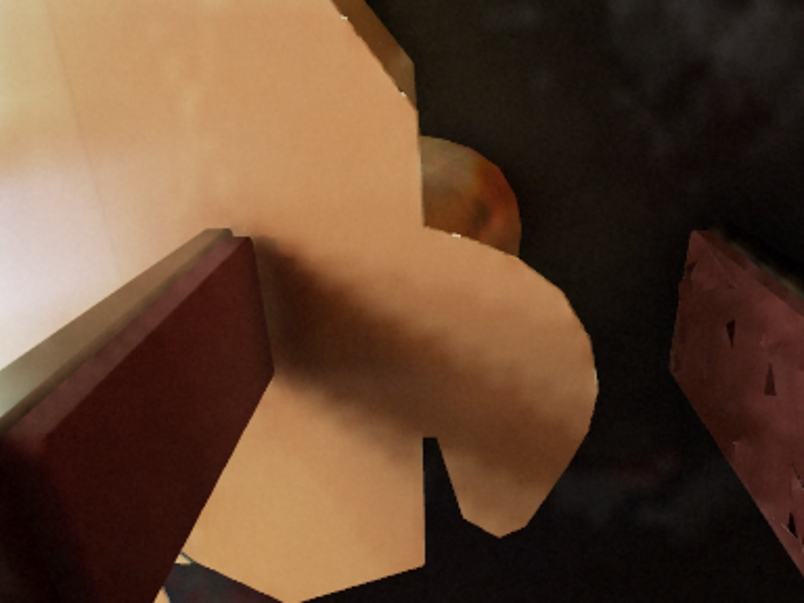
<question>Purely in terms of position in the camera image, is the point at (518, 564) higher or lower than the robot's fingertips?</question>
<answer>lower</answer>
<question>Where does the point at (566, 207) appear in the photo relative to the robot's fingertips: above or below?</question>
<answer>above</answer>
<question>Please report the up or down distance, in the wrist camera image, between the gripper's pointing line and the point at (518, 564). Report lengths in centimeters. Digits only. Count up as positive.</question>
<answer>-8</answer>
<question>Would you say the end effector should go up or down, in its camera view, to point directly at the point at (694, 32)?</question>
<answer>up</answer>
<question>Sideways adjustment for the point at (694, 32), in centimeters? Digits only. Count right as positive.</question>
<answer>+3</answer>
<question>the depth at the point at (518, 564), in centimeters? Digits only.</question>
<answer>13</answer>
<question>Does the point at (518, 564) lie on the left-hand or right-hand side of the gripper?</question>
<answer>right</answer>
